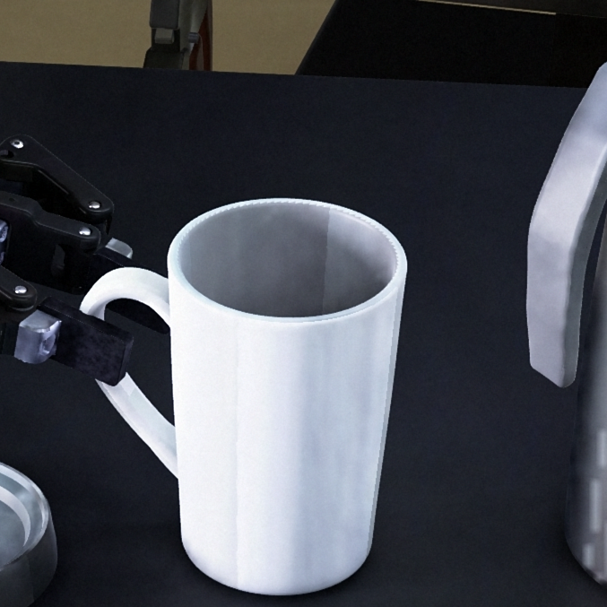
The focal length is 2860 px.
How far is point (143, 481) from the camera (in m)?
1.116
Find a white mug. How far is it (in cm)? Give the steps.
Location: (264, 302)
Endpoints: (208, 575), (254, 200)
Size in pixels = √((254 - 208)² + (575 - 200)²) = 378 px
Actual size ≈ 14.0 cm
Depth = focal length · actual size / size in pixels = 2860 · 14.0 / 378 = 105.9 cm
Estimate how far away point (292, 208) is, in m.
1.055
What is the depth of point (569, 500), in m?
1.077
